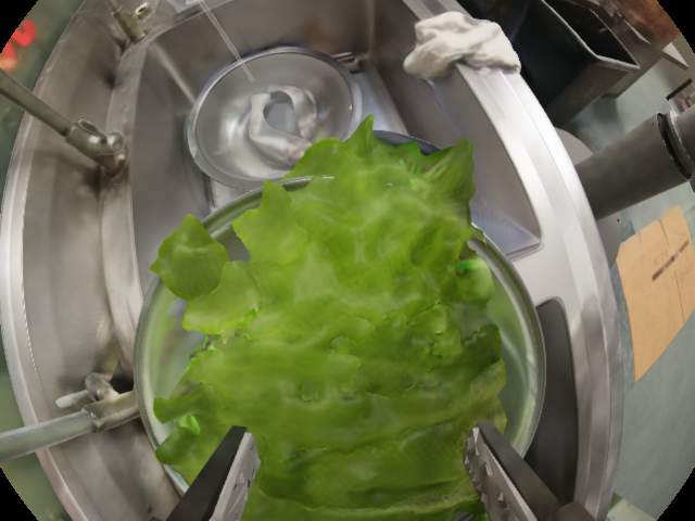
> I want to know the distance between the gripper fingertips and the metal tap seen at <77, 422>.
8.6 inches
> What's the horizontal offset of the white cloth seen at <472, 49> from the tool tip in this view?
right 5.6 inches
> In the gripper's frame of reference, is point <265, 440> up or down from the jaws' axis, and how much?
down 2.3 inches
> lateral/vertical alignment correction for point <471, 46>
right 5.6 inches; up 11.4 inches
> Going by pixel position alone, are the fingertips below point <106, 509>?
no
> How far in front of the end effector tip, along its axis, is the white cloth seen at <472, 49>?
7.9 inches
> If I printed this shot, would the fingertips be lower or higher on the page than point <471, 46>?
lower
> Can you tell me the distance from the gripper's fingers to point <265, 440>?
4.0 inches
